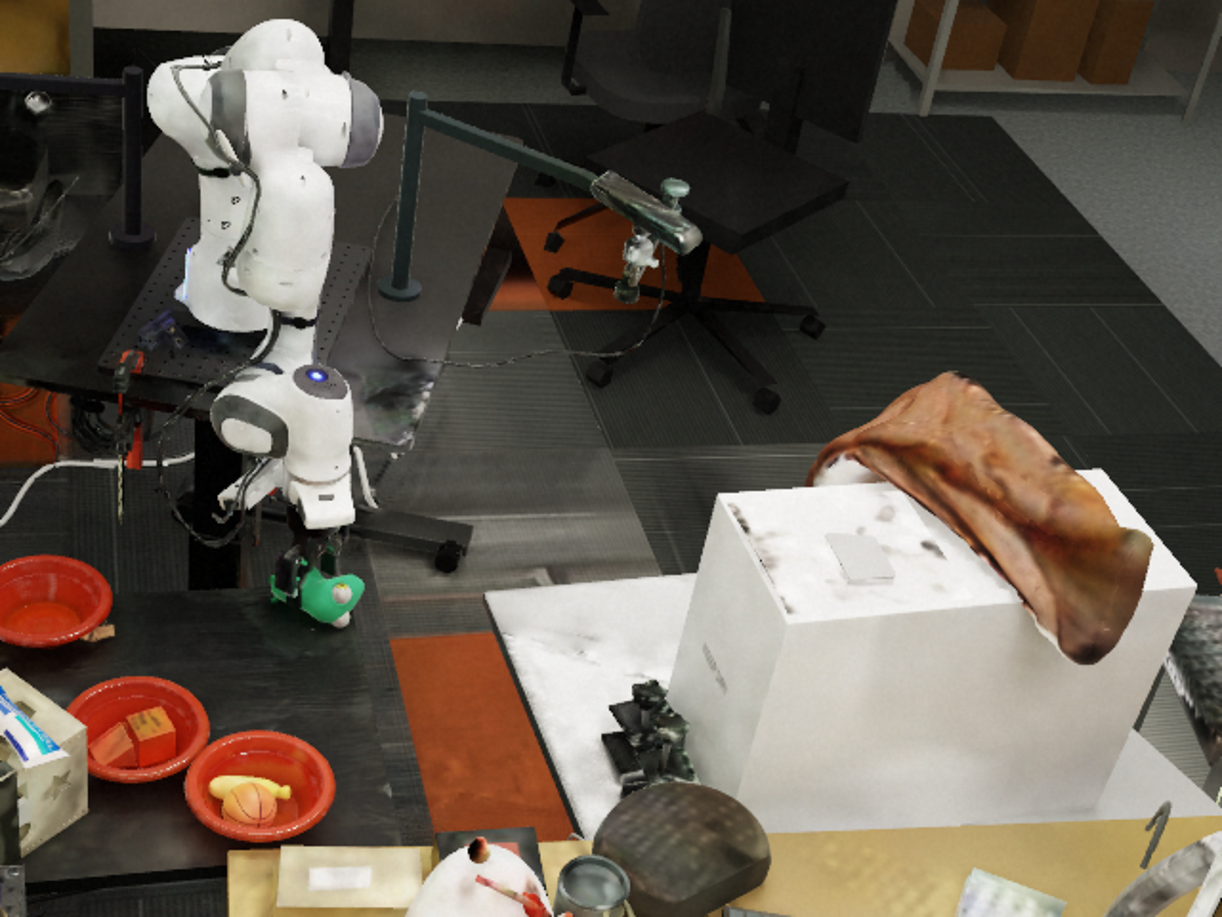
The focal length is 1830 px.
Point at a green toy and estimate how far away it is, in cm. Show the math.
Position in the image: (319, 604)
Edge pixels: (318, 620), (338, 577)
Span in pixels = √((338 - 318)² + (620 - 577)²) = 47 px
Actual span ≈ 6.5 cm
Depth = focal length · actual span / span in pixels = 1830 · 6.5 / 47 = 253.1 cm
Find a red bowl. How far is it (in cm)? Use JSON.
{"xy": [33, 618], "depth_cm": 242.3}
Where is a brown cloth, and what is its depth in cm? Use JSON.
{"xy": [1096, 562], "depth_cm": 217.4}
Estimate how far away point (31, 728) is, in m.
2.032
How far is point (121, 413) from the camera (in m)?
2.546
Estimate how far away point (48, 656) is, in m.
2.371
